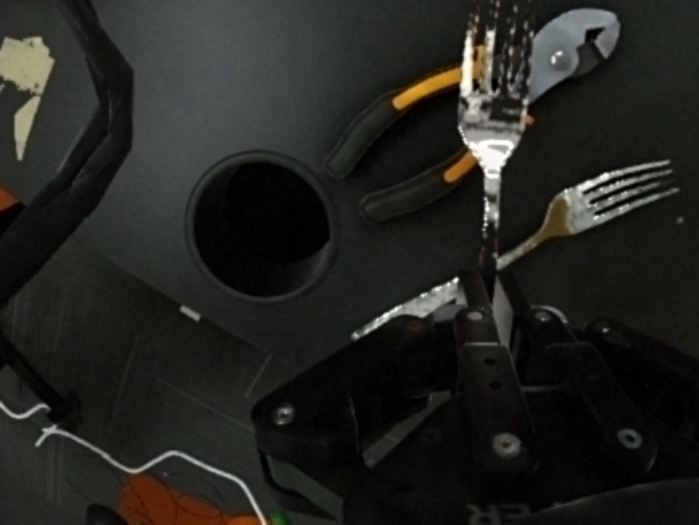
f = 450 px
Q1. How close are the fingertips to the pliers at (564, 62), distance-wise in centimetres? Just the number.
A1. 11.1

